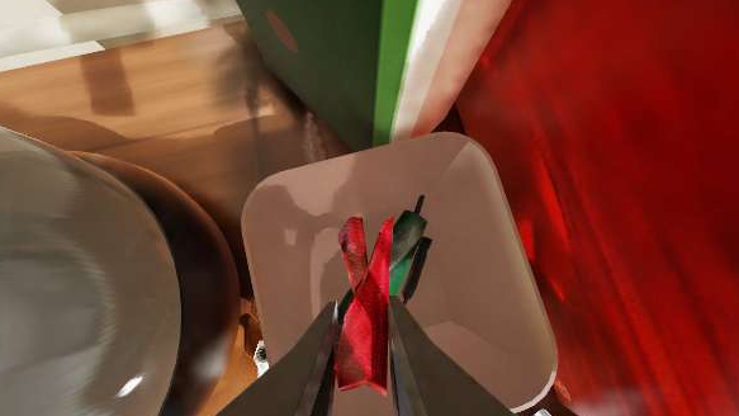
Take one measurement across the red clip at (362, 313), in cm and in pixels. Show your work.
Actual span: about 5.5 cm
Opposite edges: (359, 386), (365, 242)
Apparent span = sqrt((365 - 359)^2 + (386 - 242)^2) = 144 px
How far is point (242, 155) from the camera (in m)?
0.182
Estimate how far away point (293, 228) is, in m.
0.151
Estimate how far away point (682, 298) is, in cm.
8.0
